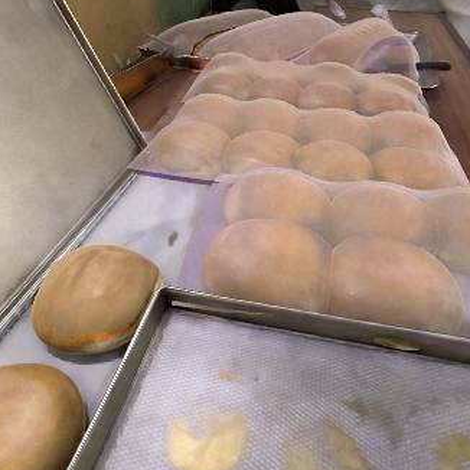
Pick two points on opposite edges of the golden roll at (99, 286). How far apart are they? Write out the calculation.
Real size ≈ 11.1 cm
Endpoints: (62, 352), (123, 246)
Size in the image = sqrt((123 - 62)^2 + (352 - 246)^2) = 122 px
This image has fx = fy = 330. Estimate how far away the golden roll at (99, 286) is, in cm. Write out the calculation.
Distance = focal length * real size / size in the image = 330 * 11.1 / 122 = 30.0 cm
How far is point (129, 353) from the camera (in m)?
0.268
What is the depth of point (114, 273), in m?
0.300
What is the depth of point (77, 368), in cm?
29.2
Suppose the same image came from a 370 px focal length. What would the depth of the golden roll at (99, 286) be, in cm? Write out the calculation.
Distance = focal length * real size / size in the image = 370 * 11.1 / 122 = 33.7 cm
